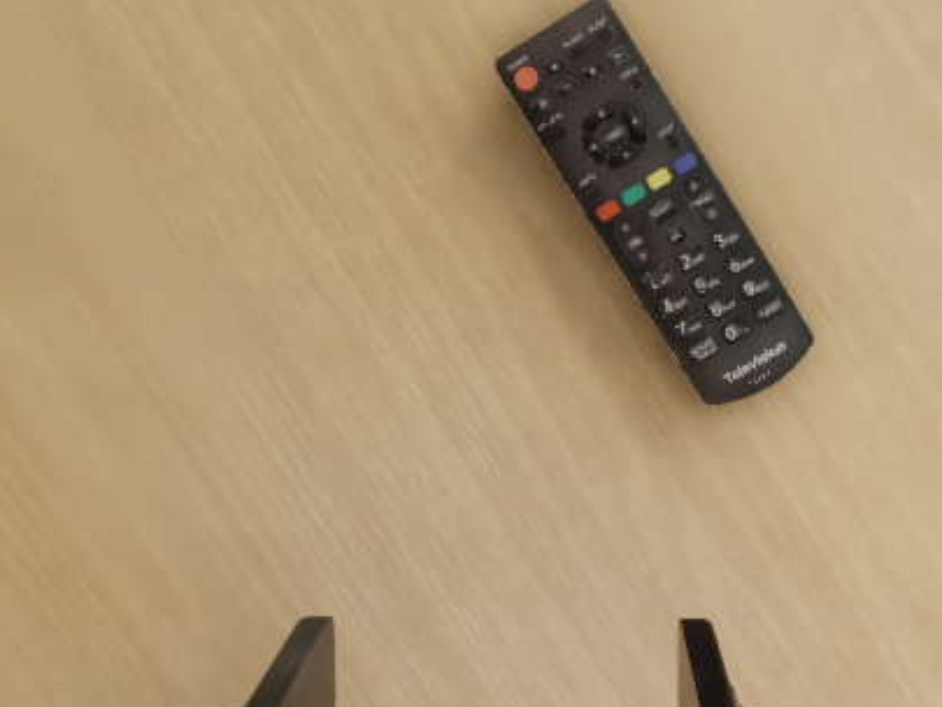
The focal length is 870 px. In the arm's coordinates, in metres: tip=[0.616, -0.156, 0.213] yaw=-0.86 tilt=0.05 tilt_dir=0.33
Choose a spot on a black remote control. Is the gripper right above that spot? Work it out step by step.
Black remote control: pixel (701, 301)
Going straight down, the gripper lands at: (533, 439)
Offset right in the image ≈ 0.064 m
Offset up in the image ≈ 0.058 m
Image right, in the arm's axes = (cos(yaw), sin(yaw)) = (cos(-0.86), sin(-0.86)) = (0.652, -0.758)
Image up, in the arm's axes = (-sin(yaw), cos(yaw)) = (0.758, 0.652)
Move = offset right * image right + offset up * image up = 0.064 * (0.652, -0.758) + 0.058 * (0.758, 0.652) = (0.086, -0.011) m
Target = tip + move = (0.616, -0.156) + (0.086, -0.011) = (0.702, -0.167) m
Length of the move = sqrt(0.086^2 + (-0.011)^2) = 0.087 m
Lined up (within 0.02 m)? 0.087 >= 0.02, so no
